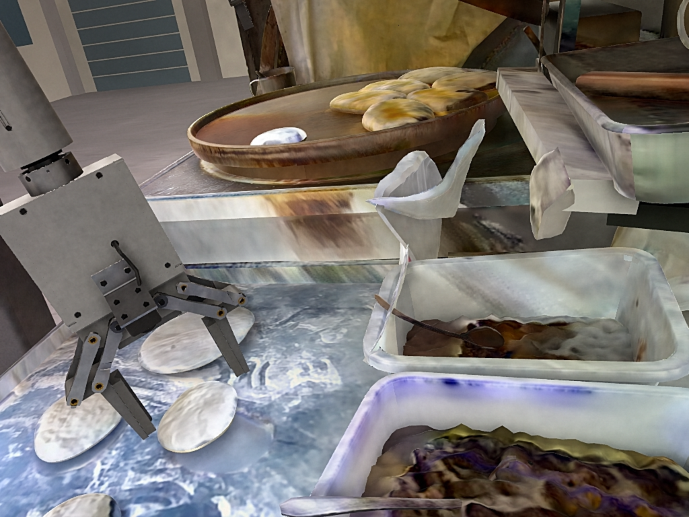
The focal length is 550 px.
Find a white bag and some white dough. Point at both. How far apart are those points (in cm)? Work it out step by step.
White bag: at (417, 196), depth ≈ 51.7 cm
White dough: at (186, 415), depth ≈ 55.0 cm
Difference across the image ≈ 31.6 cm
Depth difference = 55.0 − 51.7 = 3.3 cm
Total distance = √(difference across the image² + depth difference²) = √(31.6² + 3.3²) = 31.8 cm
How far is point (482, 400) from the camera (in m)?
0.390
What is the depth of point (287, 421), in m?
0.555
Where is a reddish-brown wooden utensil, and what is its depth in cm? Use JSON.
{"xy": [677, 87], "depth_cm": 40.9}
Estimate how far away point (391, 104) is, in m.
0.854
